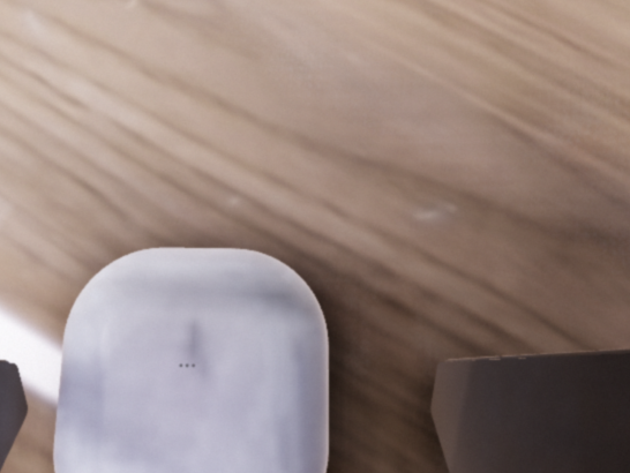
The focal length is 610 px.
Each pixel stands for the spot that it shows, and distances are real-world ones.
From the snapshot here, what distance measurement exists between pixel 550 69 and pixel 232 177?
0.075 meters

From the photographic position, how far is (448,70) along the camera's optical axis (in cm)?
13.7

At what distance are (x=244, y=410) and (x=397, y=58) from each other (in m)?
0.084

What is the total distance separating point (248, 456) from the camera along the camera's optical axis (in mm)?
96

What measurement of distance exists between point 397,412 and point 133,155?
7.7 centimetres

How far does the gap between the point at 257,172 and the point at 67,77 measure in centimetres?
4.8

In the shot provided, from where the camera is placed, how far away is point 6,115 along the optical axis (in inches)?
5.10

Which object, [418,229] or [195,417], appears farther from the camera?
[418,229]

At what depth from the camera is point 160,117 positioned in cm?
13.1

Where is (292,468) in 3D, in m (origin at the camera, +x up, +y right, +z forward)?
(-0.036, -0.004, 0.097)

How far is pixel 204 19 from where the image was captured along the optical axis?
0.447 ft

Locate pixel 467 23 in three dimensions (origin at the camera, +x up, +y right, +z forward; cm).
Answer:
(4.9, 3.5, 13.9)

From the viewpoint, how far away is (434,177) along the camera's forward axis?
13.2cm

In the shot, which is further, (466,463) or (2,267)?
(2,267)

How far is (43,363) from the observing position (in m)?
0.121

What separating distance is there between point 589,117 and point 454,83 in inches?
1.18

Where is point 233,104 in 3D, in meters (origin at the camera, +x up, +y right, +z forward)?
(0.029, -0.018, 0.133)

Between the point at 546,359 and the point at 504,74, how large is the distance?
8.6 centimetres

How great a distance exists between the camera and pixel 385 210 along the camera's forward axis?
0.131 m

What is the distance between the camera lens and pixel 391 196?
0.131 m

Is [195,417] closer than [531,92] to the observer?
Yes
